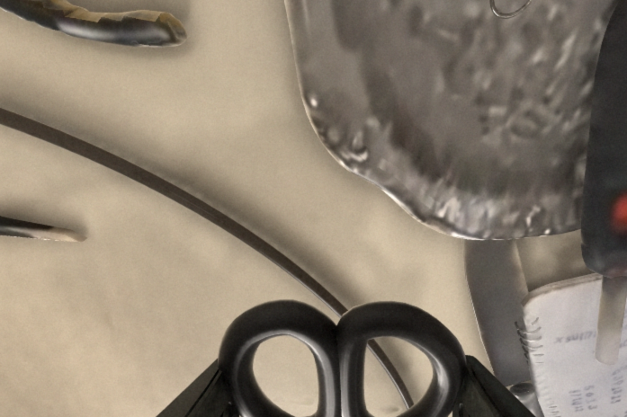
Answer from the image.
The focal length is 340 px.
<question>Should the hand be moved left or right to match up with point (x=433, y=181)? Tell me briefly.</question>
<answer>To reach point (x=433, y=181), the hand has to go right.</answer>
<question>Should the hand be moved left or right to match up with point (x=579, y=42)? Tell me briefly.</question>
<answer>To reach point (x=579, y=42), the hand has to go right.</answer>
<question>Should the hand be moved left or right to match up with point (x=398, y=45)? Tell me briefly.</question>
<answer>To reach point (x=398, y=45), the hand has to go right.</answer>
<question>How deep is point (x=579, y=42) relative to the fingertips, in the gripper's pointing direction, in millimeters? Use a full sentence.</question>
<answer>Looking down the gripper's axis, the fingertips are behind point (x=579, y=42) by 70 millimeters.</answer>
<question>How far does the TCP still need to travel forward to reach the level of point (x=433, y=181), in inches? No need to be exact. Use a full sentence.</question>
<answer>Only counting the approach direction, point (x=433, y=181) is forward of the fingertip plane by 2 inches.</answer>
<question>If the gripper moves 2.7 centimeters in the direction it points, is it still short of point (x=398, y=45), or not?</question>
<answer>yes</answer>
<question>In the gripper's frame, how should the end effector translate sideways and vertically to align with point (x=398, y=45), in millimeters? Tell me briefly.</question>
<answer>The gripper should go 18 millimeters right and 81 millimeters up.</answer>
